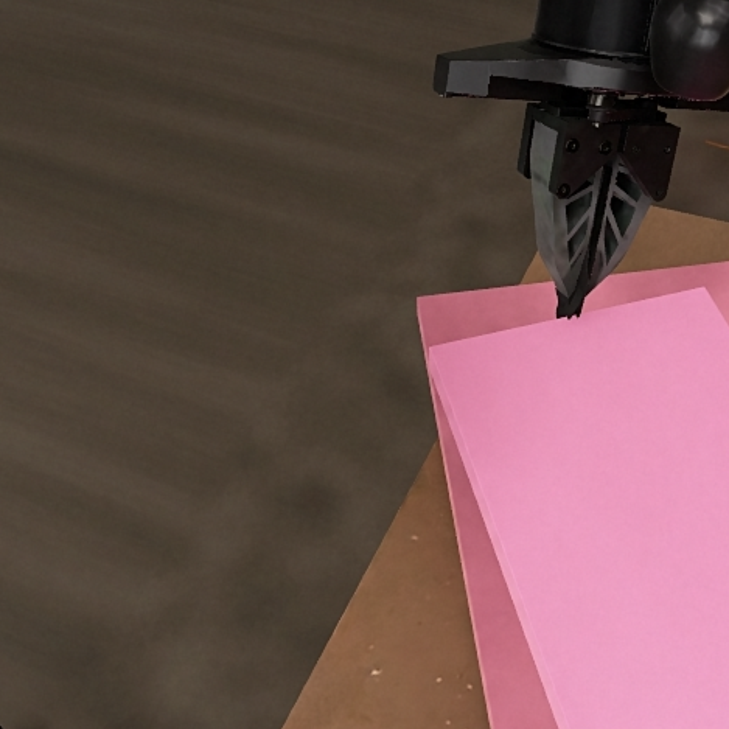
(1) Tell me how far it is between the point at (463, 406) and the point at (661, 706). Report lengths in millimeters. Leave out the unit.
Solution: 143
(2) Tell me how far it is between the point at (630, 36) and the point at (502, 689). Report lengths in millimeters. Leave out the unit.
Solution: 290
(3) Tell me how far it is between the point at (676, 101) and the point at (552, 653). Report lengths in millimeters. Leave out the unit.
Solution: 231
(4) Estimate the camera's range to the point at (667, 608). Report lengths in millimeters. Leave out the unit.
Solution: 395
(5) Say the depth of the point at (630, 36). Report lengths in millimeters. Leave out the unit.
Solution: 413
(6) What's the depth of the point at (552, 653) in this frame (millimeters)? Leave out the unit.
Solution: 387
(7) Report the depth value at the point at (661, 706). Report lengths in millimeters. Leave out the unit.
Solution: 372
(8) The point at (676, 101) — depth (millimeters)? Leave out the unit.
Solution: 453
